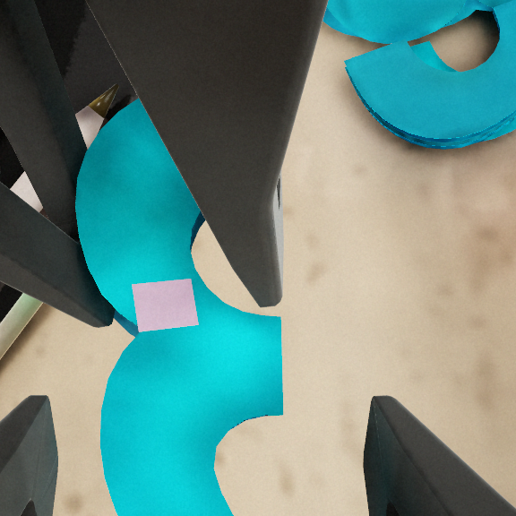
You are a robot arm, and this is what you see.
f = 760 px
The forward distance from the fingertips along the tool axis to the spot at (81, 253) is 1.7 centimeters.
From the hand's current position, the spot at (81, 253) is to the left.
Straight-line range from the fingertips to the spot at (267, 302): 2.0 centimeters.
